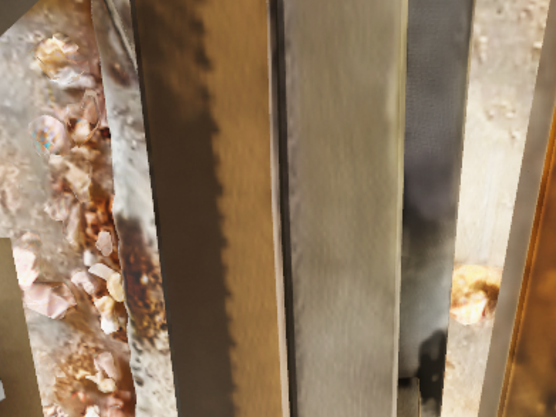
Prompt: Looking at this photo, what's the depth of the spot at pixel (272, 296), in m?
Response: Approximately 0.163 m

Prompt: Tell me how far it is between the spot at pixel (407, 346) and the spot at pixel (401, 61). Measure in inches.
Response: Approximately 17.1 in

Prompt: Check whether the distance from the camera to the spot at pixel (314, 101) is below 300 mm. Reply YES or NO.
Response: YES

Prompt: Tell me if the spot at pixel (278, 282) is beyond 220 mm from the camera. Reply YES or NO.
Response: NO

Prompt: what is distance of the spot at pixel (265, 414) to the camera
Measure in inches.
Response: Approximately 7.0 in

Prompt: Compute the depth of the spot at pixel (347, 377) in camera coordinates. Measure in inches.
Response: Approximately 6.7 in

